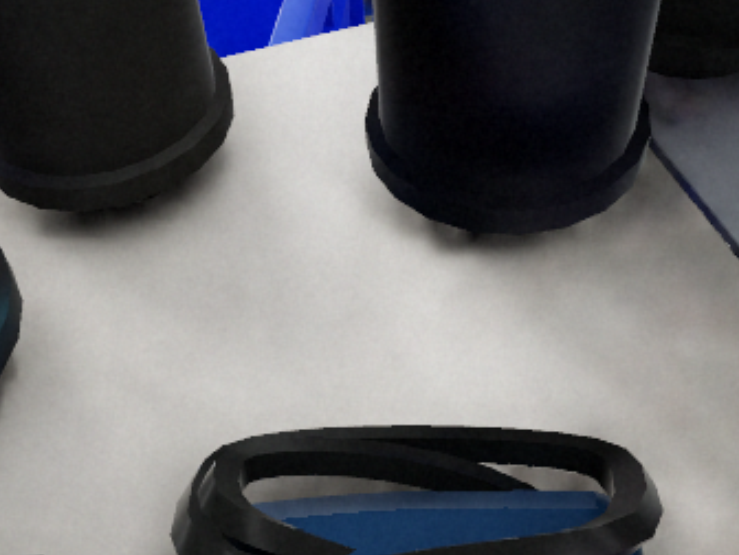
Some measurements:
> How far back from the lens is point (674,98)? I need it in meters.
approximately 0.171 meters
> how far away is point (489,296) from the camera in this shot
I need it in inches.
approximately 5.6 inches
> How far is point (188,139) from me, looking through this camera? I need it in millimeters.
approximately 153 millimeters
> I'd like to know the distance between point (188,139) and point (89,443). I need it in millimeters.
approximately 52 millimeters
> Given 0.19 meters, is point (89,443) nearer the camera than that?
yes
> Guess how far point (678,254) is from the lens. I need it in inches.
approximately 5.8 inches
